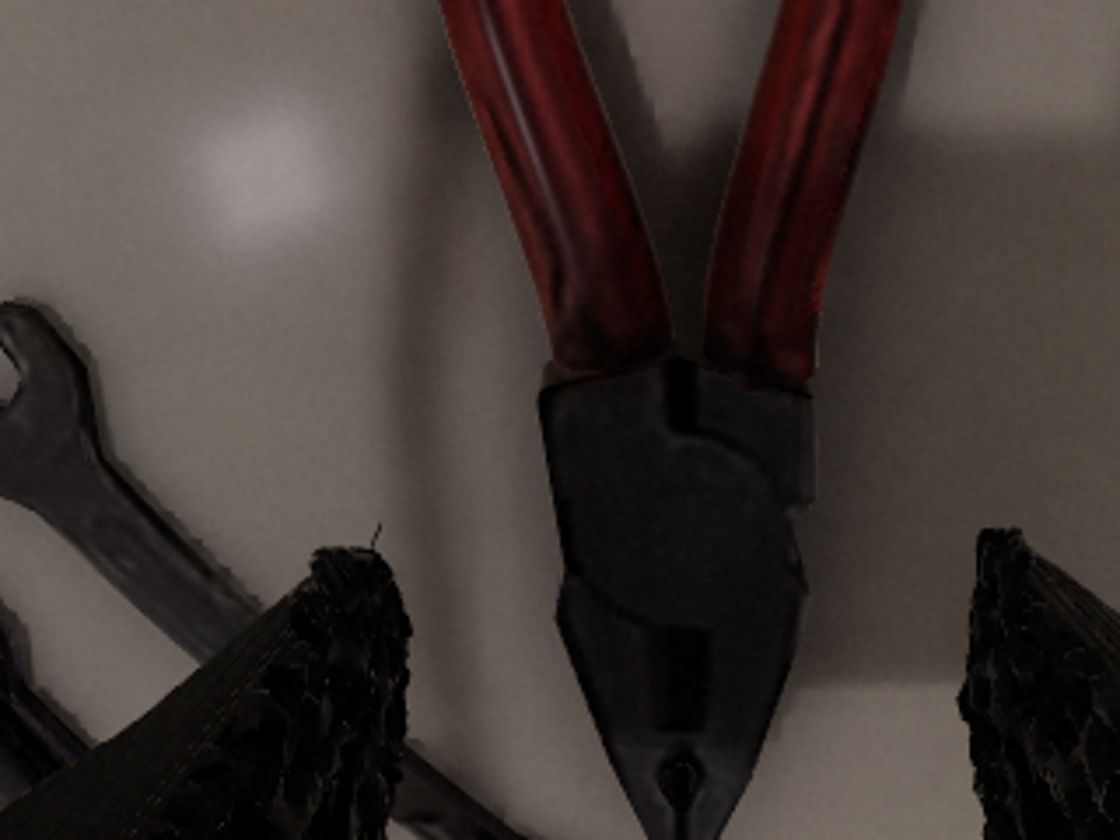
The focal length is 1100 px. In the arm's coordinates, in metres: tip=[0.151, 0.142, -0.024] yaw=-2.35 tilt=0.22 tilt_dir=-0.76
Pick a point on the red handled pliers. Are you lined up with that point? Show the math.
Red handled pliers: pixel (656, 509)
Going straight down, the gripper lands at: (679, 475)
Gap right in the picture ≈ -0.003 m
Gap up in the picture ≈ -0.004 m
Picture right, in the arm's axes = (cos(yaw), sin(yaw)) = (cos(-2.35), sin(-2.35)) = (-0.703, -0.711)
Picture up, in the arm's axes = (-sin(yaw), cos(yaw)) = (0.711, -0.703)
Move = gap right * picture right + gap up * picture up = -0.003 * (-0.703, -0.711) + (-0.004) * (0.711, -0.703) = (-0.001, 0.005) m
New position = tip + move = (0.151, 0.142) + (-0.001, 0.005) = (0.150, 0.147) m
Length of the move = sqrt((-0.001)^2 + 0.005^2) = 0.005 m
Lined up (within 0.02 m)? 0.005 < 0.02, so yes
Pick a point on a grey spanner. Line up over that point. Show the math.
Grey spanner: pixel (152, 572)
Going straight down, the gripper lands at: (679, 475)
Gap right in the picture ≈ -0.074 m
Gap up in the picture ≈ -0.020 m
Picture right, in the arm's axes = (cos(yaw), sin(yaw)) = (cos(-2.35), sin(-2.35)) = (-0.703, -0.711)
Picture up, in the arm's axes = (-sin(yaw), cos(yaw)) = (0.711, -0.703)
Move = gap right * picture right + gap up * picture up = -0.074 * (-0.703, -0.711) + (-0.020) * (0.711, -0.703) = (0.038, 0.067) m
New position = tip + move = (0.151, 0.142) + (0.038, 0.067) = (0.189, 0.209) m
Length of the move = sqrt(0.038^2 + 0.067^2) = 0.077 m
Already lined up (within 0.02 m)? 0.077 >= 0.02, so no
